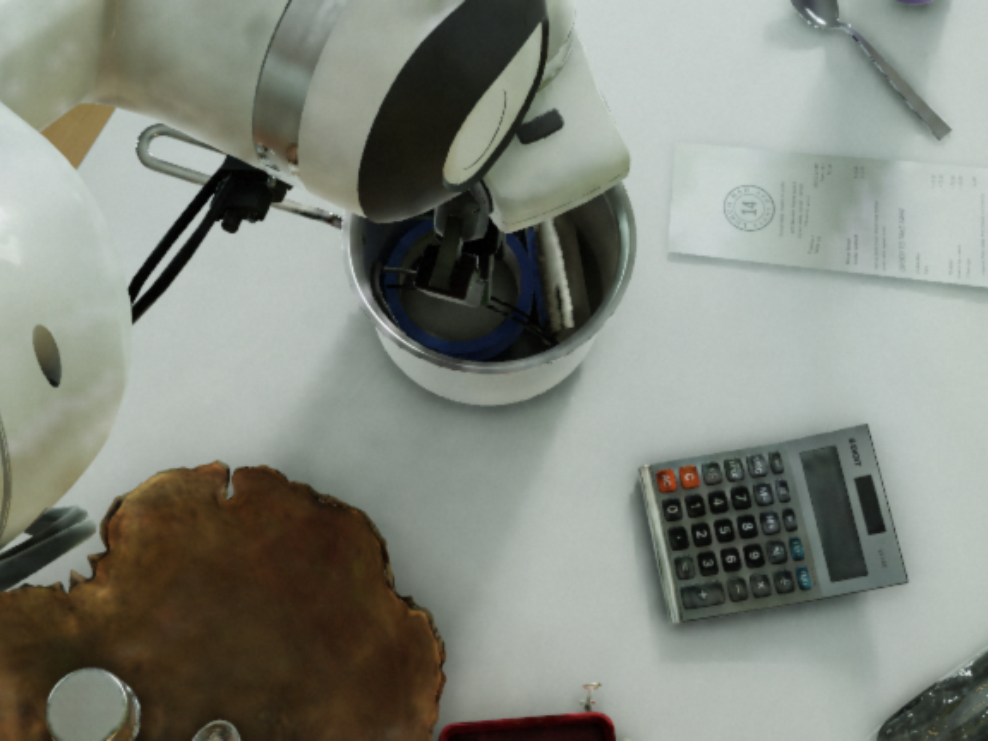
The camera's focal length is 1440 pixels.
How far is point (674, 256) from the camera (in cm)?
94.7
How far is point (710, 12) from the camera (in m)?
1.002
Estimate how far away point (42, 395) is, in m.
0.327
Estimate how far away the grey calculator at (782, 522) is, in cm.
85.0
